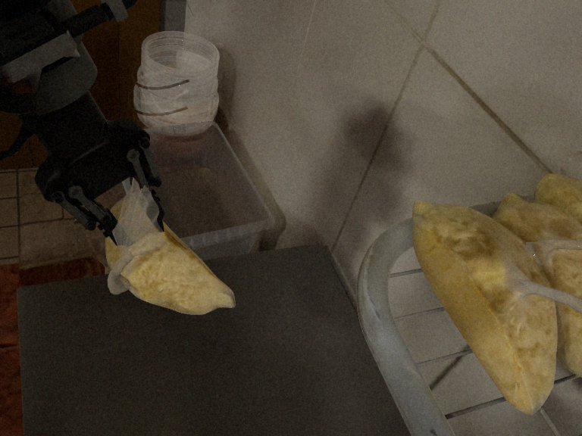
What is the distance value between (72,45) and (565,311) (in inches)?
13.50

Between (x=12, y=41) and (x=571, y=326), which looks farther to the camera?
(x=571, y=326)

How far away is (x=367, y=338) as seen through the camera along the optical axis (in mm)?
324

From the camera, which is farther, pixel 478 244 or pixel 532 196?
pixel 532 196

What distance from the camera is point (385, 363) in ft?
1.017

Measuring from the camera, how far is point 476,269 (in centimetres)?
32.9

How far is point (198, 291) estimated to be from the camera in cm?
47.1

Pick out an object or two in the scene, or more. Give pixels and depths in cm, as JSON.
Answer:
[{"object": "filled yellow bag", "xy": [134, 268], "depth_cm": 46.7}, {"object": "wire shelf", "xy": [428, 421], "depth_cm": 28.5}]

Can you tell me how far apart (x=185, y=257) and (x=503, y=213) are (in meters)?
0.276

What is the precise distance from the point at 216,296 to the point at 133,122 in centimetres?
17.2

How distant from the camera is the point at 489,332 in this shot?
0.315m

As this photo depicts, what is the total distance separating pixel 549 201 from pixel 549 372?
0.152m

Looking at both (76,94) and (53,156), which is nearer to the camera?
(76,94)

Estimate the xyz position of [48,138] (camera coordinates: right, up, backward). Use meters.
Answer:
(-0.172, 0.056, -0.365)

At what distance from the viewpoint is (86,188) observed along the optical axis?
408 millimetres

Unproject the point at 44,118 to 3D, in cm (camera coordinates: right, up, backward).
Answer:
(-16.8, 6.8, -35.1)

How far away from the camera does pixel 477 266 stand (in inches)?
12.98

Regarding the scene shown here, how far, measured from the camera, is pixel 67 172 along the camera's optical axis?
0.392 metres
